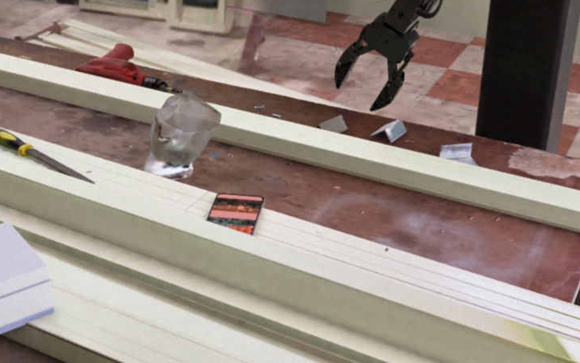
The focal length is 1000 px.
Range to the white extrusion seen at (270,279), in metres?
1.29
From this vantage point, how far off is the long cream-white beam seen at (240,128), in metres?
1.76
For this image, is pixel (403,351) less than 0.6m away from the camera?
No
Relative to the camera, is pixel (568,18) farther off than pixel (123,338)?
Yes
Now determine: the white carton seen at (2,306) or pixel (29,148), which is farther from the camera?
pixel (29,148)
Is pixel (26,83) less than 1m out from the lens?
No
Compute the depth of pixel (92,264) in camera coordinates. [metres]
1.38
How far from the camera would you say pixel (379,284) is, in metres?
1.23
